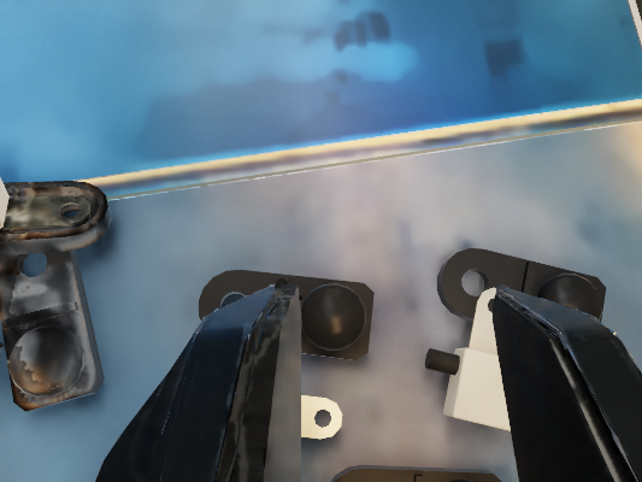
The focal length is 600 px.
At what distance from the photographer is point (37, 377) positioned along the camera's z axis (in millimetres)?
138

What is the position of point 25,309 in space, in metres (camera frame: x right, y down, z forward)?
(-0.072, 0.017, 0.147)

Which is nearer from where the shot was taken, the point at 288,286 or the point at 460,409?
the point at 288,286

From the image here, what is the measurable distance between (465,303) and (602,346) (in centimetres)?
8.5

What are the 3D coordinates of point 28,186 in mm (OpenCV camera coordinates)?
(-73, -14, 152)

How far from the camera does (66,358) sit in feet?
0.460

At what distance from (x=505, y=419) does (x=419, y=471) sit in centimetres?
2.4

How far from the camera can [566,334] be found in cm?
7.0

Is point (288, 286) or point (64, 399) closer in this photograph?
point (288, 286)

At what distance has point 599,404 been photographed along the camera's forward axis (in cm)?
6.0

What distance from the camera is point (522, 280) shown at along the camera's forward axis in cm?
15.5

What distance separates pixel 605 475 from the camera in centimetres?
5.5

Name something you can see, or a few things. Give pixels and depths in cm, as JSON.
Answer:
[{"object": "dark bracket", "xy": [31, 319], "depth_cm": 14.5}, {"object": "white insert", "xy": [314, 405], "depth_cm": 14.5}]

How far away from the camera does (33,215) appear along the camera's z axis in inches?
5.79

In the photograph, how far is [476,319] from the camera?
151mm

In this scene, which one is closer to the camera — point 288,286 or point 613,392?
point 613,392

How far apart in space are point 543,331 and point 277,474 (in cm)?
3.7
